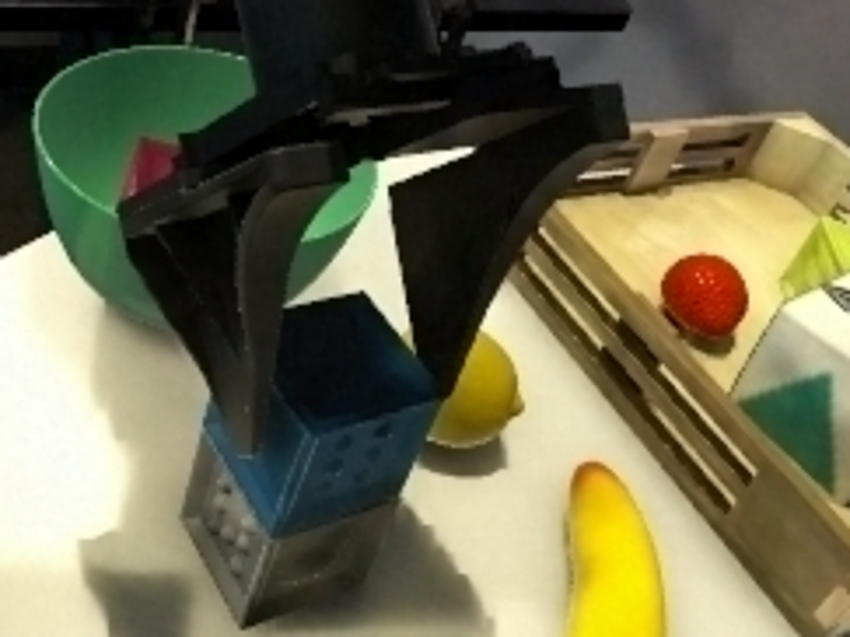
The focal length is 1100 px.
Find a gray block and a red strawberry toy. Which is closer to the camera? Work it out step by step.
Gray block: at (281, 568), depth ≈ 39.0 cm
Red strawberry toy: at (694, 299), depth ≈ 58.7 cm
Compare the depths: 39.0 < 58.7
Closer: gray block
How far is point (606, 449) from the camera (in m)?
0.53
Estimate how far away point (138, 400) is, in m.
0.47
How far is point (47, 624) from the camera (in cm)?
38.2
